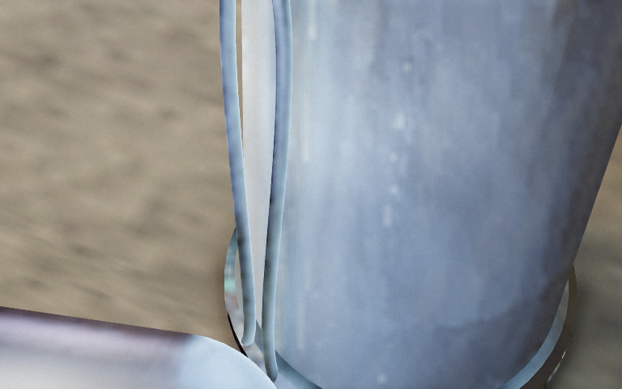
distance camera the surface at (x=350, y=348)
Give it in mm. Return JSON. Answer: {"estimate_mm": 476}
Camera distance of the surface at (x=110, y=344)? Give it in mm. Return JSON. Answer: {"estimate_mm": 337}
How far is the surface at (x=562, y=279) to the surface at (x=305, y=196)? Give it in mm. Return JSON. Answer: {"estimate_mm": 108}
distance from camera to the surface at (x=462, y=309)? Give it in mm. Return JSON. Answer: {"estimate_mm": 448}
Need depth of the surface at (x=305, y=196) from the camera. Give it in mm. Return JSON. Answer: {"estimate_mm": 421}
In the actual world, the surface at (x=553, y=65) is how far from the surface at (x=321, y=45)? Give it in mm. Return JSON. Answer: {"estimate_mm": 59}
